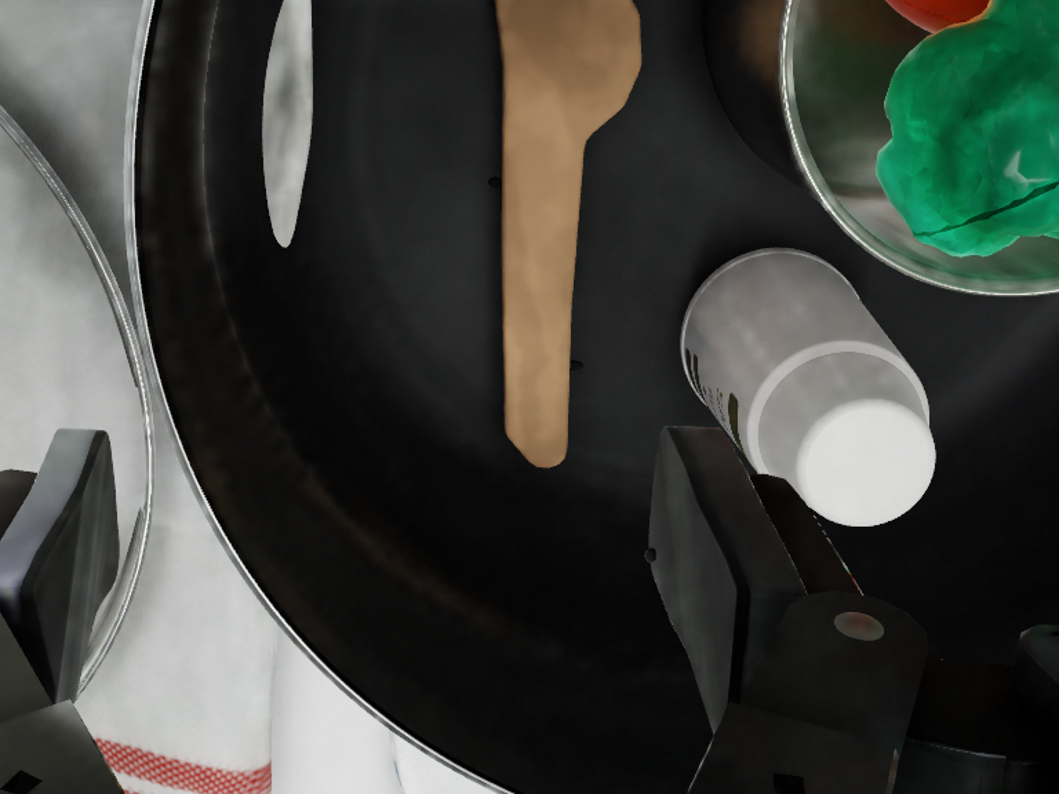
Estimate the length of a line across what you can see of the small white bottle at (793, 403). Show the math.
Real size: about 3.7 cm
Edges: (737, 447), (885, 333)
Size in pixels = sqrt((885 - 737)^2 + (447 - 333)^2) = 187 px
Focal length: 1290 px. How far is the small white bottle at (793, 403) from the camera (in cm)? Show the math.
Depth = focal length * real size / size in pixels = 1290 * 3.7 / 187 = 25.5 cm
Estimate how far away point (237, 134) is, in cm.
27.8
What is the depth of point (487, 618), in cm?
28.8
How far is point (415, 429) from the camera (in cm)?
31.6
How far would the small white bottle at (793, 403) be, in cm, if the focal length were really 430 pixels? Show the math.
Depth = focal length * real size / size in pixels = 430 * 3.7 / 187 = 8.5 cm
